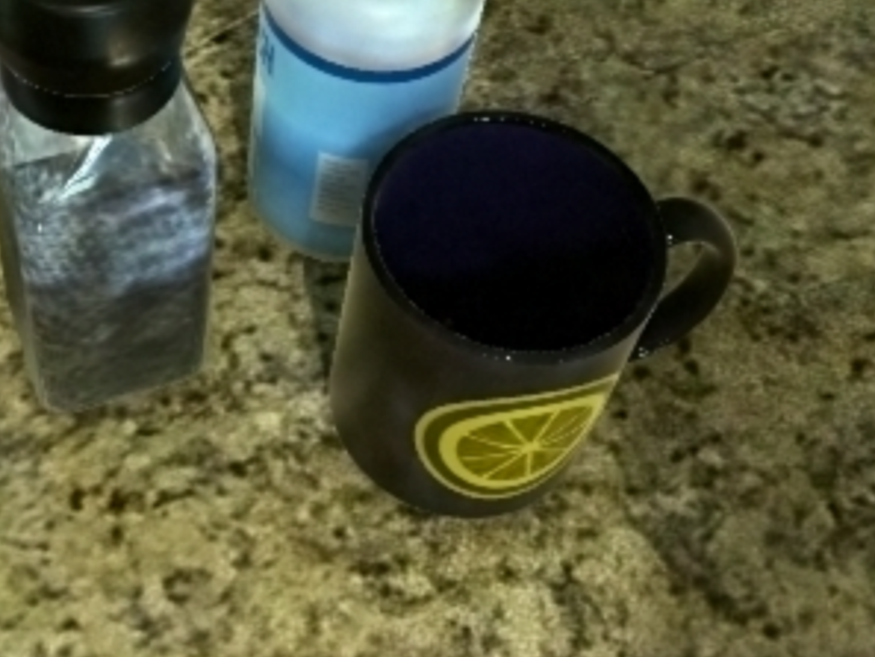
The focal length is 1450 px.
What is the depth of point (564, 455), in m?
0.42
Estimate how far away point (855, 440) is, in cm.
46.9
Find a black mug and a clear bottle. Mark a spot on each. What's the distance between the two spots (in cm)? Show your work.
Black mug: pixel (543, 357), depth ≈ 36.5 cm
Clear bottle: pixel (95, 207), depth ≈ 37.1 cm
Gap in the image plane ≈ 12.0 cm
Depth gap = 37.1 - 36.5 = 0.6 cm
Distance = √(gap in the image plane² + depth gap²) = √(12.0² + 0.6²) = 12.0 cm
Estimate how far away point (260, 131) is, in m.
0.47
